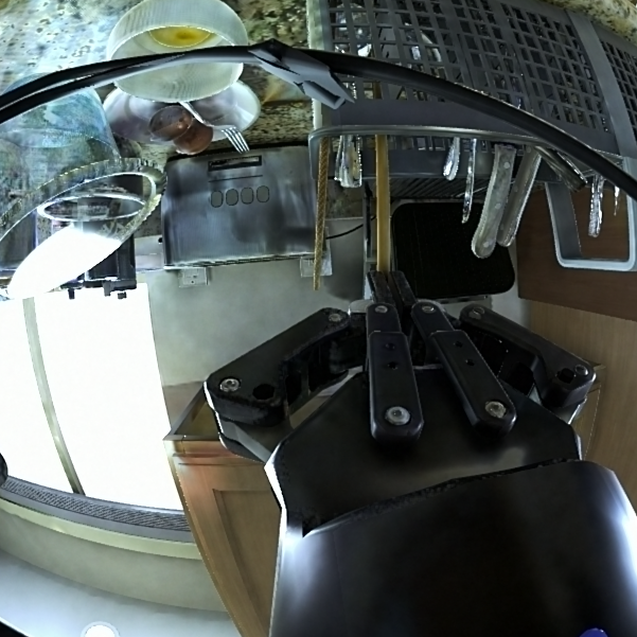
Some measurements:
1. Given the glass pie dish at 109,202 and the brown wooden chopstick at 381,159, return the one farther from the camera.
the glass pie dish
2. is pixel 255,429 nearer to camera compared to the utensil at 555,159
Reply YES or NO.
YES
3. How far is pixel 410,158 from where the picture was taken? Answer in centimeters.
23.1 centimetres
4. Pick the nearer of pixel 244,430 and the gray plastic basket at 623,105.
pixel 244,430
5. Using depth, how far is the glass pie dish at 109,202 from the gray plastic basket at 623,105? Answer in centimeters.
47.8 centimetres
6. distance camera pixel 207,196
Answer in centimeters.
46.4 centimetres
7. how far is the utensil at 555,159 from pixel 207,196 in real life
Answer in centimeters.
46.1 centimetres
